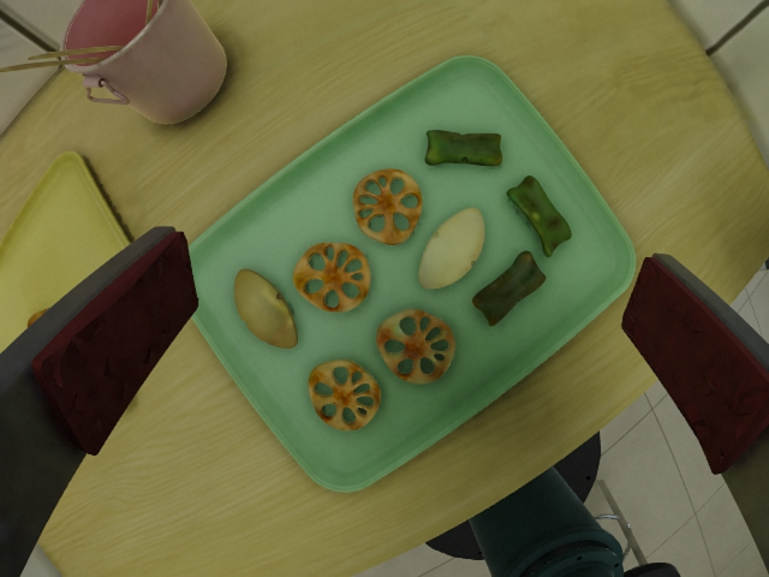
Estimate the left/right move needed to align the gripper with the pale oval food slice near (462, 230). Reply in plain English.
Best guess: 3.9 cm to the right.
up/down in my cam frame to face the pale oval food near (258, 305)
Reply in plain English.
Down, in its own frame.
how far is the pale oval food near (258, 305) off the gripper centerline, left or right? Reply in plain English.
For the pale oval food near (258, 305): 10.0 cm to the left.
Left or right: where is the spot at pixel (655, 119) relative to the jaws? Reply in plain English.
Right for the spot at pixel (655, 119).
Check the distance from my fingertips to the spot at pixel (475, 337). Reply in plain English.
approx 21.4 cm
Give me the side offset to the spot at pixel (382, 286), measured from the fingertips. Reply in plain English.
I'd say 1.5 cm to the left.
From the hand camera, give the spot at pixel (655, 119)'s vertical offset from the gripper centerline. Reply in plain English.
Looks like 3.0 cm up.
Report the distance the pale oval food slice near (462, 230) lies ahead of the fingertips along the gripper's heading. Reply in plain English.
18.8 cm or so.
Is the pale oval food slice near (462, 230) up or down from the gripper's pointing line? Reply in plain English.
To aim directly at the pale oval food slice near (462, 230), the end effector must shift, in its own frame, down.
